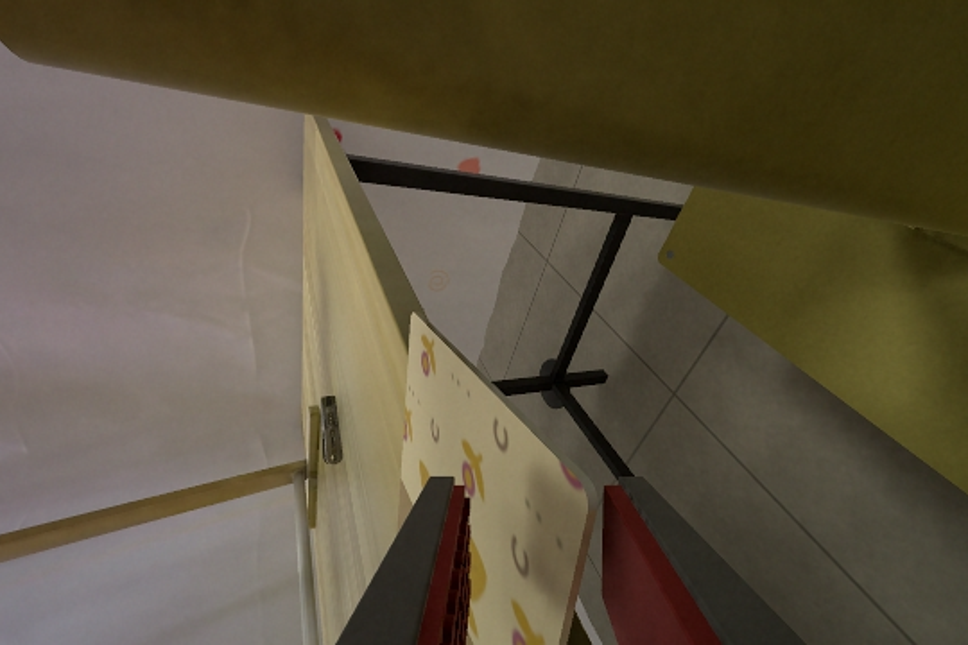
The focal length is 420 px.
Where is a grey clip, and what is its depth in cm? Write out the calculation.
Position in the image: (330, 409)
Edge pixels: (329, 396), (333, 463)
Size in the image = sqrt((333 - 329)**2 + (463 - 396)**2) = 67 px
Physical size ~ 5.7 cm
Depth = focal length * physical size / size in the image = 420 * 5.7 / 67 = 35.7 cm
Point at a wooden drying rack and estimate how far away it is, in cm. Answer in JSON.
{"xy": [40, 541], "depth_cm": 41.5}
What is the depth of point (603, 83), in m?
0.078
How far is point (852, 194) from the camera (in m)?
0.137
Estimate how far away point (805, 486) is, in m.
0.711
